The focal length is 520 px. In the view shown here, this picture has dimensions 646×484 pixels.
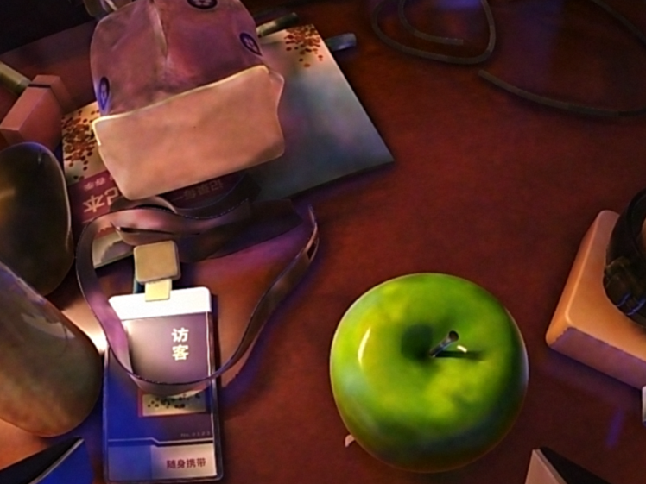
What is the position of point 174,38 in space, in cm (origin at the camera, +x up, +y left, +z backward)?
(11.8, 8.8, -28.3)

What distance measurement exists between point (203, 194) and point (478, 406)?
0.207 m

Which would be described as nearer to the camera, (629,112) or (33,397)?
(33,397)

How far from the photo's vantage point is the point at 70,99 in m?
0.363

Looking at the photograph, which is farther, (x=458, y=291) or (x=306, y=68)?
(x=306, y=68)

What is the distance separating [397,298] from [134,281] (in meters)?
0.166

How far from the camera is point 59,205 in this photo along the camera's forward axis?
28.5 cm

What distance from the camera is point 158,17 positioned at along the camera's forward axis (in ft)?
0.887

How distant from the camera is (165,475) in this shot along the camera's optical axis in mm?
224

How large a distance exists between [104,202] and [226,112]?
10.9 cm

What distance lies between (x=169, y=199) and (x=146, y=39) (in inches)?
3.82

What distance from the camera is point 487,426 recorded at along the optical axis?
0.552ft

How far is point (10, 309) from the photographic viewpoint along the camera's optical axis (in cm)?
18.4

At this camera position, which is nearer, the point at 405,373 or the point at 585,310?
the point at 405,373

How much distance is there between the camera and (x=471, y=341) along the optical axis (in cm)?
18.0

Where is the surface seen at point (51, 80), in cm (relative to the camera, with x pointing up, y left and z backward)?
(11.8, 20.3, -34.2)

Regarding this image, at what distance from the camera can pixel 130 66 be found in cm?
27.4
